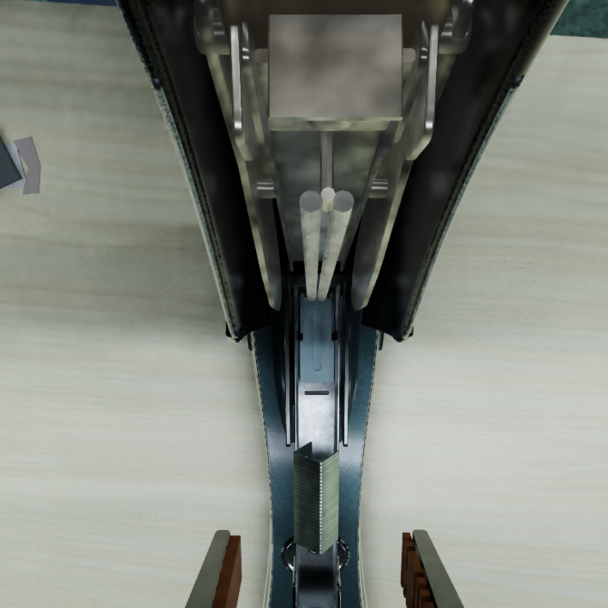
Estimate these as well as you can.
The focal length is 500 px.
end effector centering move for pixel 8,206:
Left by 11.9 cm, up by 9.7 cm
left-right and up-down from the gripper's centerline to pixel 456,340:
Right by 5.6 cm, up by 4.5 cm
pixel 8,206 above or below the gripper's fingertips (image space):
Above
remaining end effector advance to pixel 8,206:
7.4 cm
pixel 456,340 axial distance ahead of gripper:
7.4 cm
